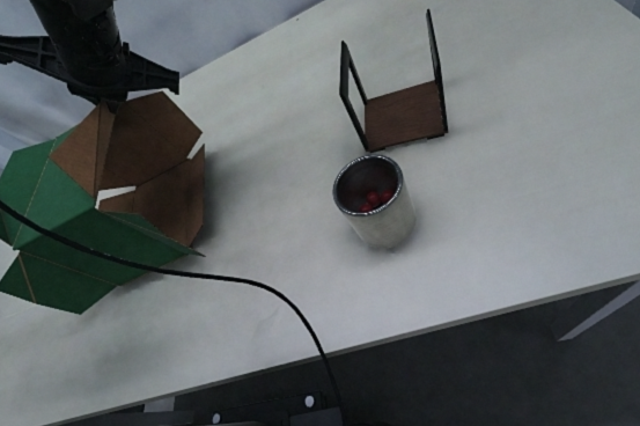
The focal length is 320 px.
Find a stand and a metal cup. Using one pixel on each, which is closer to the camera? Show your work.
Stand: at (385, 129), depth ≈ 42.5 cm
Metal cup: at (379, 227), depth ≈ 30.8 cm
Compare the depths: 30.8 < 42.5
Closer: metal cup
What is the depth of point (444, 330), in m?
0.979
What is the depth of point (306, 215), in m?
0.419
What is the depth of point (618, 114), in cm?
32.6
